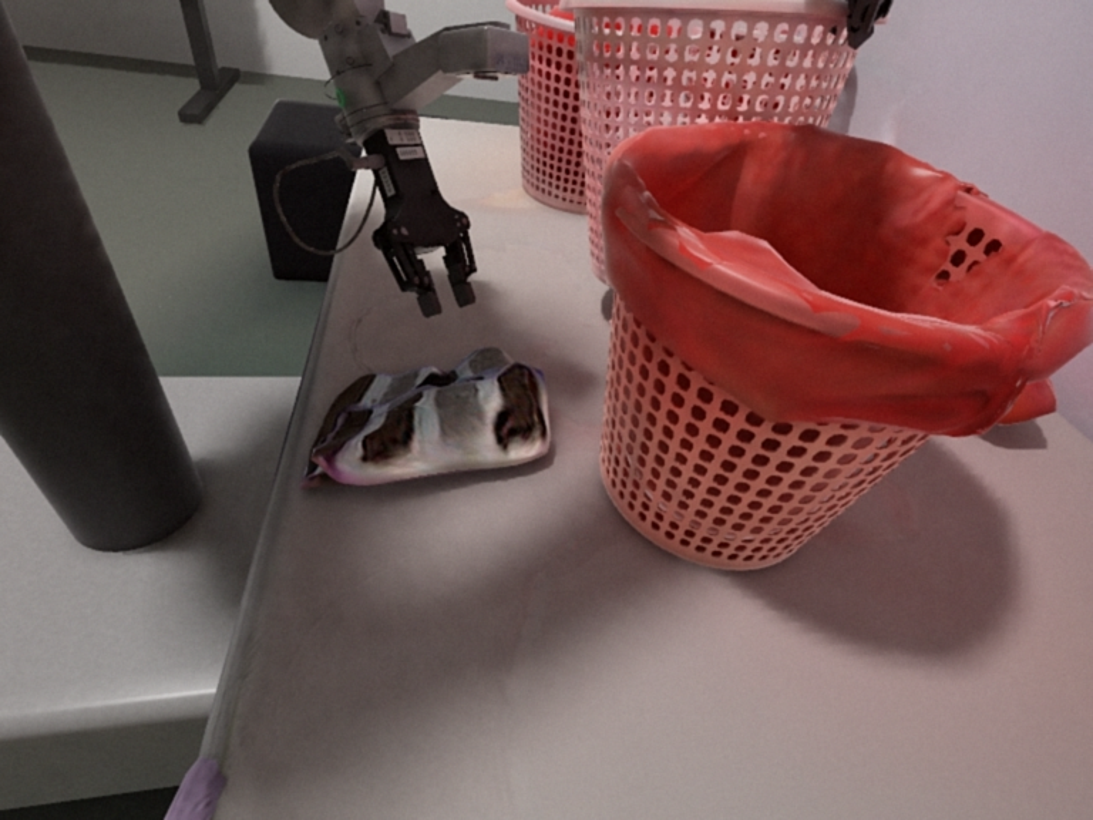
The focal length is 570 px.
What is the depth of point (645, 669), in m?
0.391
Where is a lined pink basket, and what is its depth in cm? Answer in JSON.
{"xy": [820, 268], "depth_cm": 48.8}
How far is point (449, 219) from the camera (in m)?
0.495
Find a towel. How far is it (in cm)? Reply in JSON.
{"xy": [491, 424], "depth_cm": 48.8}
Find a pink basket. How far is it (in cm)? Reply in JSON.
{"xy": [780, 20], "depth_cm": 43.5}
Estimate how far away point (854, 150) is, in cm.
44.6
